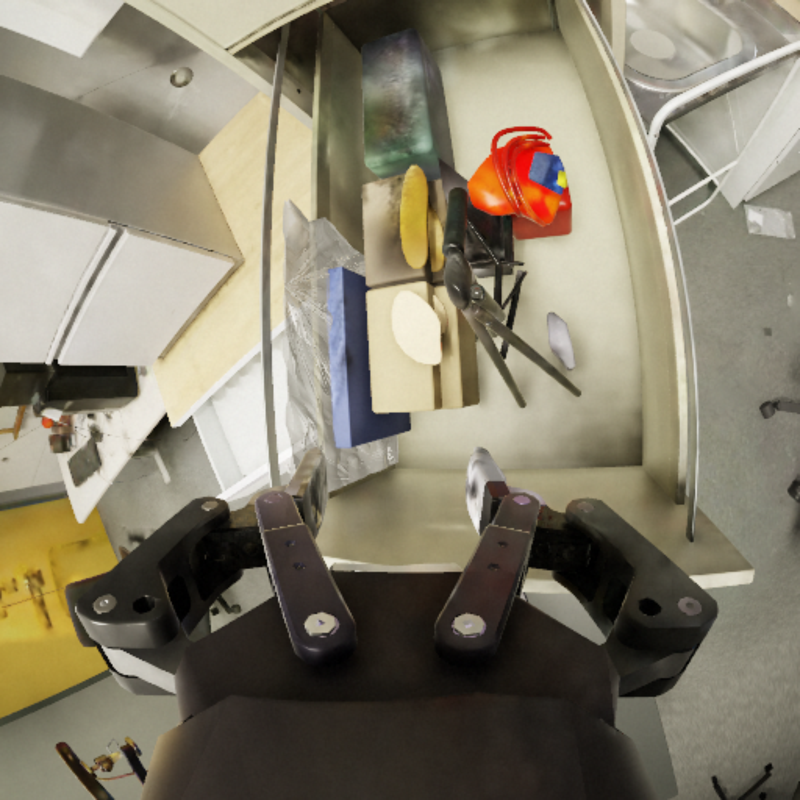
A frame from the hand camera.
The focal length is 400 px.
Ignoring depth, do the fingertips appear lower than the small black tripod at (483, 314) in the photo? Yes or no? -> yes
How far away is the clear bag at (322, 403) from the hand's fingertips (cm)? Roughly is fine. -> 21 cm
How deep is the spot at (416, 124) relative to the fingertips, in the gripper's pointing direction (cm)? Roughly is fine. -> 29 cm
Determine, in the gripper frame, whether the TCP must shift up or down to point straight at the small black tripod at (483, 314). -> up
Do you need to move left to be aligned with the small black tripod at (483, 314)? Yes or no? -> no
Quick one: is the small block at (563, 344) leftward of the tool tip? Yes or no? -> no
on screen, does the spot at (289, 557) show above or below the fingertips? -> below
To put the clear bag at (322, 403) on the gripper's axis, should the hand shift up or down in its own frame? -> down
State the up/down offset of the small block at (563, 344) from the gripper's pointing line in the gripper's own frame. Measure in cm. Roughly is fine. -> up by 3 cm
